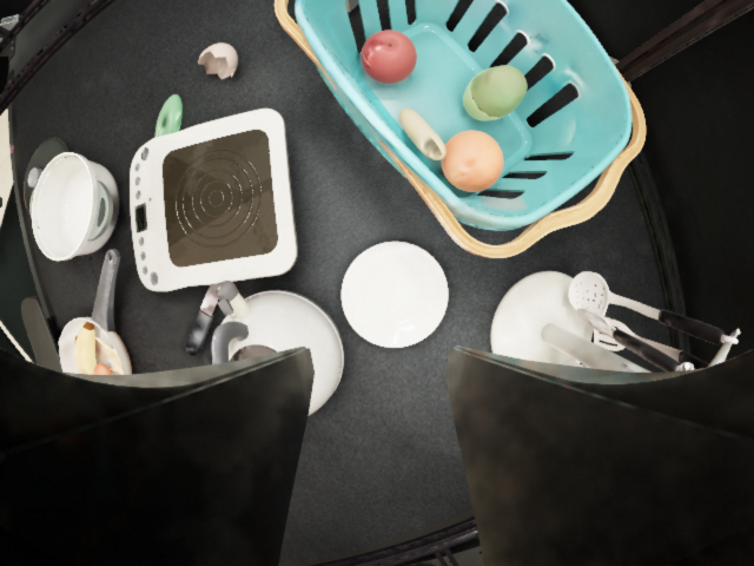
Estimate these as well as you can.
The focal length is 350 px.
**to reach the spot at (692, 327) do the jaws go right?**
yes

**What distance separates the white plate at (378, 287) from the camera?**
The white plate at (378, 287) sits about 12.9in away.

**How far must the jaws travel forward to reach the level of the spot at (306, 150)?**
Estimated 10.2in.

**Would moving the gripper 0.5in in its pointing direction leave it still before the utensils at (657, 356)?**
yes

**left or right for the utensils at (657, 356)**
From what I can see, right.

